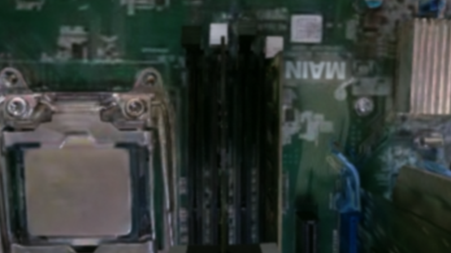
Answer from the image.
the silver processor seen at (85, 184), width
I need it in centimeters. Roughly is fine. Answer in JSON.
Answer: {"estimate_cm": 5}
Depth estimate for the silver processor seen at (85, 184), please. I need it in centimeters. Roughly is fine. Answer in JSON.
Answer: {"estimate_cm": 12}
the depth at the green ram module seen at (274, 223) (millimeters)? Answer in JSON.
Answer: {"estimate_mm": 103}
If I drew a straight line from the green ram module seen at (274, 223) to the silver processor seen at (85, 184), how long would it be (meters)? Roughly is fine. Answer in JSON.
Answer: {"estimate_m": 0.08}
